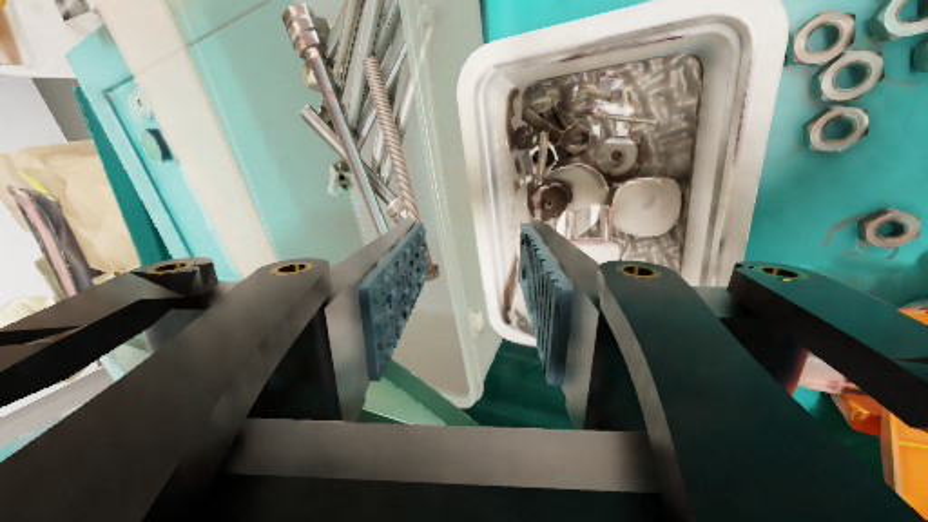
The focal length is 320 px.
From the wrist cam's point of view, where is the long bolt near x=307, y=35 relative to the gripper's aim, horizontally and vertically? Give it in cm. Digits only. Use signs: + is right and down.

(-10.3, -10.2)

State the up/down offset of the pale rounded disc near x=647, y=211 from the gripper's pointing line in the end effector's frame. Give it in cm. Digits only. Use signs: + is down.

-0.7

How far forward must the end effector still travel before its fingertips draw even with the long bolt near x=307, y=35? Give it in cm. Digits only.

10.9

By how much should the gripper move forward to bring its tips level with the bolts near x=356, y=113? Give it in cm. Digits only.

11.1

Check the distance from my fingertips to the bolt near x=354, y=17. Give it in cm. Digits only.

16.1

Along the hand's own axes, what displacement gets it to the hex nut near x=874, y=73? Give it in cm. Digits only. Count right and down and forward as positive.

(+15.0, -6.3, +3.3)

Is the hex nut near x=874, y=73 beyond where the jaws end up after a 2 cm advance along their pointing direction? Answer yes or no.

Yes.

